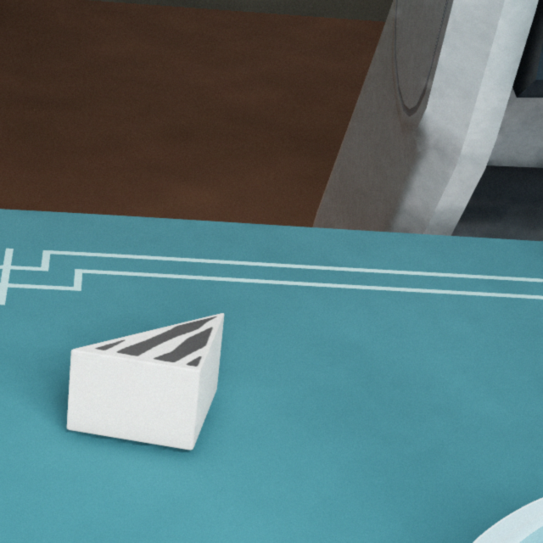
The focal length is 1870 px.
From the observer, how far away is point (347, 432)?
2.071 feet

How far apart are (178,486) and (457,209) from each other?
32.9 centimetres

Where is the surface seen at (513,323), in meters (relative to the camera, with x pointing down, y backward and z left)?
(0.020, -0.717, -0.093)

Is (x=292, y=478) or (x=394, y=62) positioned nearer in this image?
(x=292, y=478)

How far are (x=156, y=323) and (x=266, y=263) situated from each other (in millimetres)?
72

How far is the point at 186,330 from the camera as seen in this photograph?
61.7 cm

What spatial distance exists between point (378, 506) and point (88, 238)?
0.21m

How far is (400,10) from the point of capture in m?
0.89

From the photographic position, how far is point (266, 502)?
0.59 m

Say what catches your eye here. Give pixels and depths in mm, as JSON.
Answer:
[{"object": "white striped triangle block", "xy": [183, 372], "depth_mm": 594}]

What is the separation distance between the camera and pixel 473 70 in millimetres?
801

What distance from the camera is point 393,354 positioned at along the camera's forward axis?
0.69 meters

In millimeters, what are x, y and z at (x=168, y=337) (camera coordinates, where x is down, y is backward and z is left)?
(22, -611, 34)

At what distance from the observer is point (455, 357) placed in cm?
68.7

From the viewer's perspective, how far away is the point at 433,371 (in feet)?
2.22

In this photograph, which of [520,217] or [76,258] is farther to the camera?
[520,217]

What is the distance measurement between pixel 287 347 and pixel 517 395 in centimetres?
8.5

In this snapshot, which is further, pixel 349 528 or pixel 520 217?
pixel 520 217
